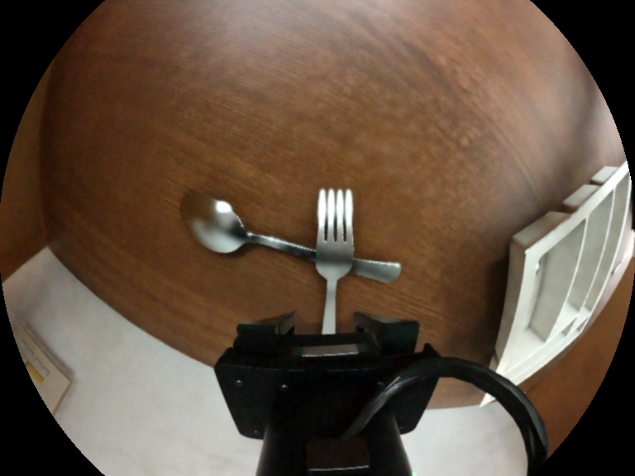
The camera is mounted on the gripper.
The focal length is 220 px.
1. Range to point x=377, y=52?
10.5 cm.
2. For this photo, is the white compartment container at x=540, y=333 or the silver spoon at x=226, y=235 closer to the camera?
The silver spoon.
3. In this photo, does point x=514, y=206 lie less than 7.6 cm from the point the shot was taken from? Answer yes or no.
No.
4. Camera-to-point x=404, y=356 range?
8.0 cm.
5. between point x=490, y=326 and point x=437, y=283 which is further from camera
Point x=490, y=326.
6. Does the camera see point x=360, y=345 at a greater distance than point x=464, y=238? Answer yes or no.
No.
